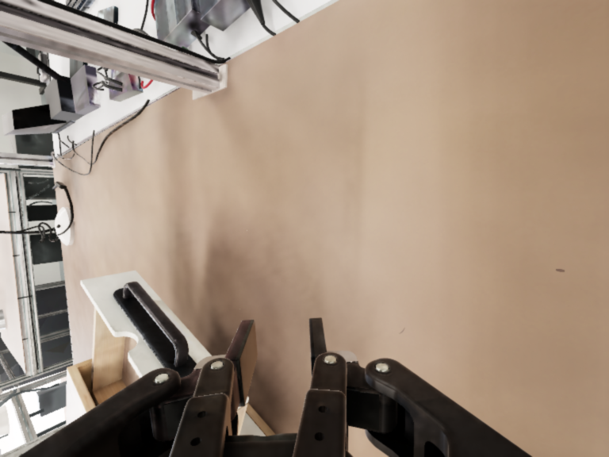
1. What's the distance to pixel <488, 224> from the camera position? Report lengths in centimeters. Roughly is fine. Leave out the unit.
28
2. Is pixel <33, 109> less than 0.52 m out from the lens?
no
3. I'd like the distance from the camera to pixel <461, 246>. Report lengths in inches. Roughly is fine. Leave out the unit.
12
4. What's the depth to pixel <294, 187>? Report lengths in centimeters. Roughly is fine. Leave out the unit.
43
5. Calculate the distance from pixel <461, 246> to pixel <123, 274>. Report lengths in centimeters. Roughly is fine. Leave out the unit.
51
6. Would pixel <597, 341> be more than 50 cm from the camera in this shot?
no
